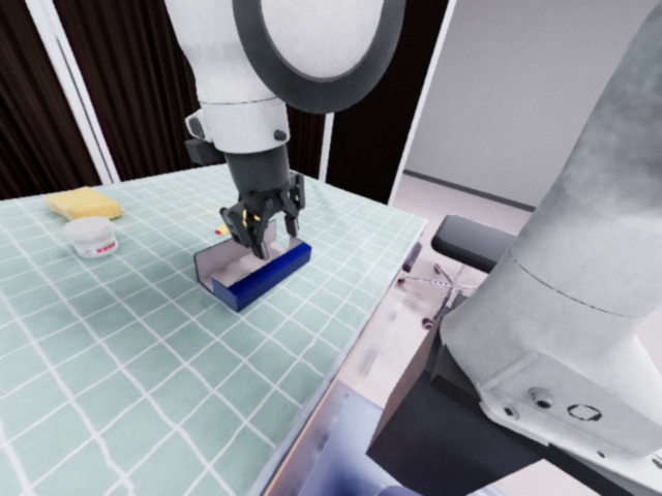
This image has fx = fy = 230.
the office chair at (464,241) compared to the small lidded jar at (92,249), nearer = small lidded jar
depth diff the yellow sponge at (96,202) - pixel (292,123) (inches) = -26.2
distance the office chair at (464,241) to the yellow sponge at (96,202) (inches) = 52.9
